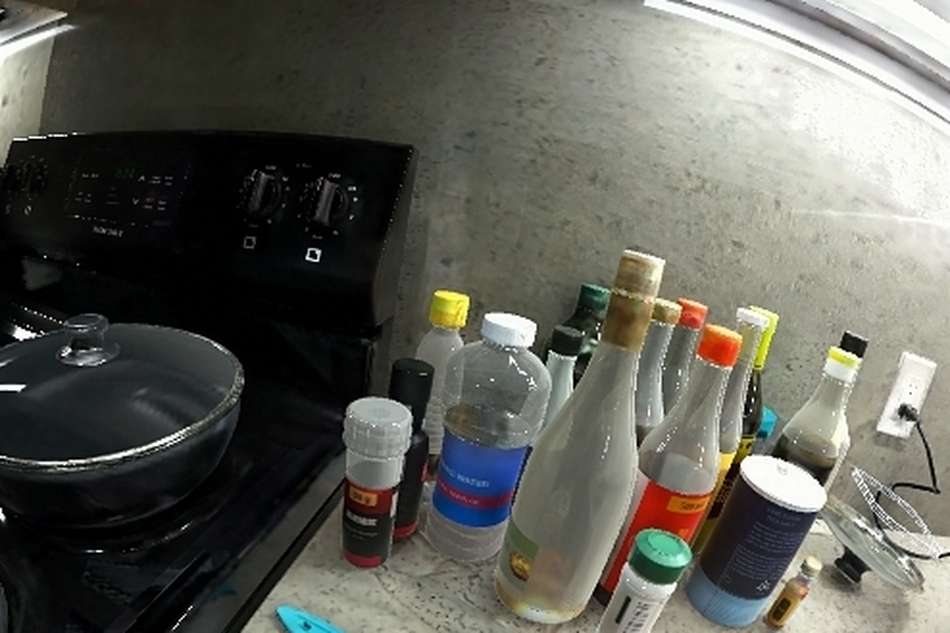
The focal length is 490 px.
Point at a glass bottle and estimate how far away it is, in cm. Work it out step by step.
Pixel: (554, 489)
Opposite edges: (536, 442), (636, 475)
Size in pixels = sqrt((636 - 536)^2 + (475 - 442)^2) = 105 px
Real size ≈ 7.4 cm
Distance from the camera = focal length * real size / size in pixels = 490 * 7.4 / 105 = 34.5 cm
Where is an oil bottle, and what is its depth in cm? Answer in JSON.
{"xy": [793, 445], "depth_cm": 39.2}
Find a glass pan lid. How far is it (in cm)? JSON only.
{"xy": [87, 381], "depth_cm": 26.9}
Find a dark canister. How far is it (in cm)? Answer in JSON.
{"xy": [752, 572], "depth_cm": 34.7}
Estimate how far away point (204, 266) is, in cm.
46.4
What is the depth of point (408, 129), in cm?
50.5
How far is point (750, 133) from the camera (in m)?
0.443
